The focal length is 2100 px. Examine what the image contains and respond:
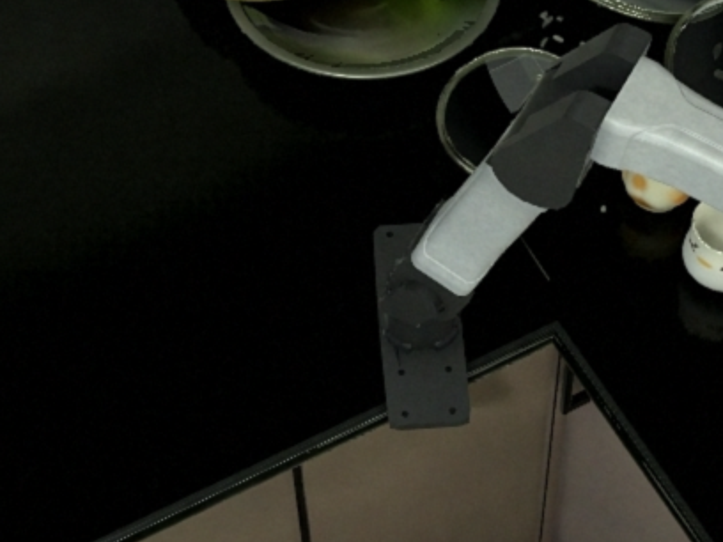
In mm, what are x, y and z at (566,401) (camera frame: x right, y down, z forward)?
(191, 122, 1970)

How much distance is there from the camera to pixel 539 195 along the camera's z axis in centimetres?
147.5

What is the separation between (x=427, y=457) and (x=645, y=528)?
0.217 meters

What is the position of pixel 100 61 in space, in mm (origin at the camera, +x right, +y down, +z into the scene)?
(-247, -199, 1980)

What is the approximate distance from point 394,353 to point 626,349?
198 millimetres

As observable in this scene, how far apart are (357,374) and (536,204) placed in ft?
1.181

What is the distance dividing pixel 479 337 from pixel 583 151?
43.2 cm

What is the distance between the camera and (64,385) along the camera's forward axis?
179.7 cm

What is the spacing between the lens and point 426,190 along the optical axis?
6.208ft

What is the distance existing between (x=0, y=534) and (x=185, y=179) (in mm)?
376

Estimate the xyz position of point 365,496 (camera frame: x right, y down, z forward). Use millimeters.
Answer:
(4, 218, 2031)

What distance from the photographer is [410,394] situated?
1.776 metres

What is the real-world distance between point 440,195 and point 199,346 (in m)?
0.260

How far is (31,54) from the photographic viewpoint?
1.987 metres

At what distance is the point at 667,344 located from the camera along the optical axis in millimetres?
1802

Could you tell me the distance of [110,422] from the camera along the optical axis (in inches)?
69.97

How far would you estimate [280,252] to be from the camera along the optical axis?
1862mm

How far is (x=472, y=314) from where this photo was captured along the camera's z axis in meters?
1.823

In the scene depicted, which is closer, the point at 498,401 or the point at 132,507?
the point at 132,507
